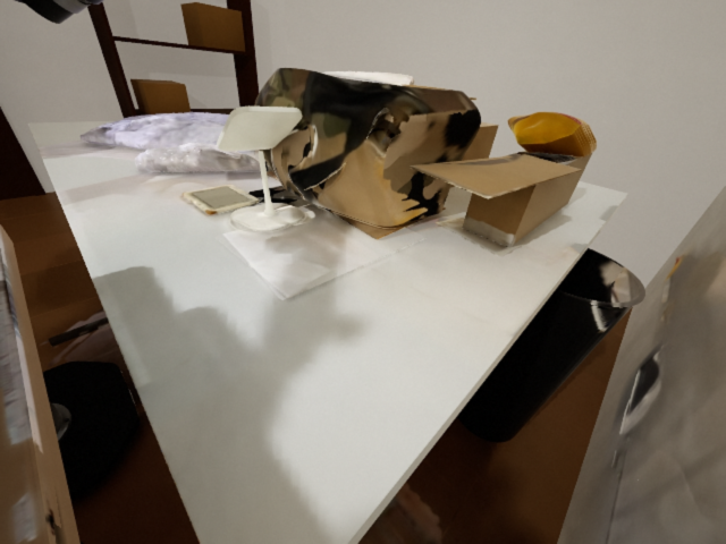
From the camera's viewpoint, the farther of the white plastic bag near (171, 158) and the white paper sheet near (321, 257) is the white plastic bag.
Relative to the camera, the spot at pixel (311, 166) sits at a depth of 526 mm.
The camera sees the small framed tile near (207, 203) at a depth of 578 mm.
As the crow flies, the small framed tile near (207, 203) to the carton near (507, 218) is 566 mm.
